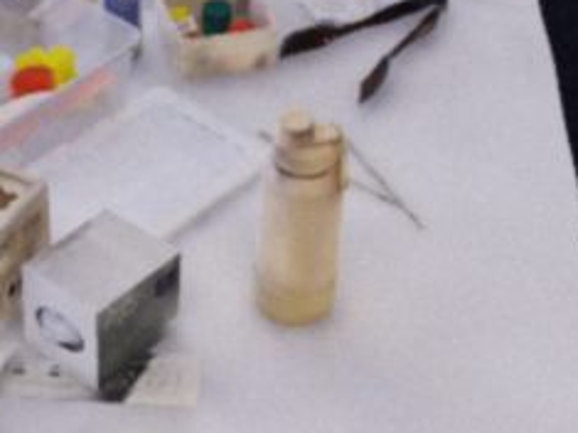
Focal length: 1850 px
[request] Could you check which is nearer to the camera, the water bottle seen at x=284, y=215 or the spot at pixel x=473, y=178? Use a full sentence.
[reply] Checking the water bottle seen at x=284, y=215 against the spot at pixel x=473, y=178, the one with less depth is the water bottle seen at x=284, y=215.
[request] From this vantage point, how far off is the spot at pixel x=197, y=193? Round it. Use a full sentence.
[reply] Looking through the camera, the spot at pixel x=197, y=193 is about 221 cm away.
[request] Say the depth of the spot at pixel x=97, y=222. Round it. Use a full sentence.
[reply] Measured from the camera, the spot at pixel x=97, y=222 is 201 cm away.
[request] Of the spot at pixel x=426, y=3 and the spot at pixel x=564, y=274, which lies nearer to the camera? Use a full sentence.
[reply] Weighing the spot at pixel x=426, y=3 against the spot at pixel x=564, y=274 for camera distance, the nearer is the spot at pixel x=564, y=274.
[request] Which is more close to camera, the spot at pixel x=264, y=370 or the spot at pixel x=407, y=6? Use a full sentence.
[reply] Comparing the spot at pixel x=264, y=370 with the spot at pixel x=407, y=6, the nearer to the camera is the spot at pixel x=264, y=370.
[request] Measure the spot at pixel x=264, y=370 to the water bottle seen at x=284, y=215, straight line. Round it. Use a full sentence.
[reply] A string stretched from the spot at pixel x=264, y=370 to the water bottle seen at x=284, y=215 would measure 18 cm.
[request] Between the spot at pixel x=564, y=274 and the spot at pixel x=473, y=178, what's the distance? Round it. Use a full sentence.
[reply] The actual distance between the spot at pixel x=564, y=274 and the spot at pixel x=473, y=178 is close to 19 cm.
